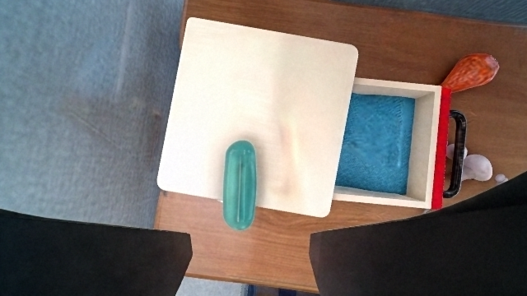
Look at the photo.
### Along the tool's pointing axis, how far past the tip is the green capsule-shaped toy at (244, 167)?
6.1 centimetres ahead.

### Along the tool's pointing axis, how far past the tip is the wooden drawer box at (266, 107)?
10.0 centimetres ahead.

### Along the tool's pointing axis, how far past the tip is the drawer at (430, 179)?
9.5 centimetres ahead.

### Along the tool's pointing axis, how far past the tip is the point at (148, 14)?
23.5 centimetres ahead.

